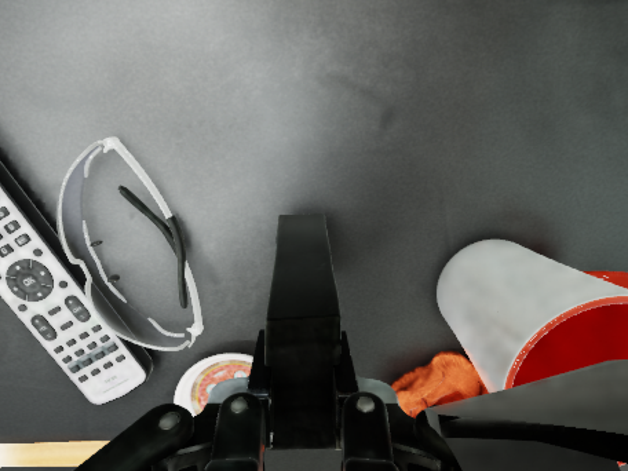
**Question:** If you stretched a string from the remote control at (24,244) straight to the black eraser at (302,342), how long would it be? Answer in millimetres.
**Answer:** 209 millimeters

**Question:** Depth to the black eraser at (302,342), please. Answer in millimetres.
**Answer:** 127 millimeters

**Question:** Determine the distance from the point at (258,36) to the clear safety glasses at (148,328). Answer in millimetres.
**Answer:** 208 millimeters

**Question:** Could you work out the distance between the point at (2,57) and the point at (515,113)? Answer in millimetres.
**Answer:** 321 millimeters

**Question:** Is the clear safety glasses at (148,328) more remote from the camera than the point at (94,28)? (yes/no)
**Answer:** Yes

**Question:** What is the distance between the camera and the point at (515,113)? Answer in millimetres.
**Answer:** 249 millimeters

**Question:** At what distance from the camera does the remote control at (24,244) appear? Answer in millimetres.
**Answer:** 236 millimeters

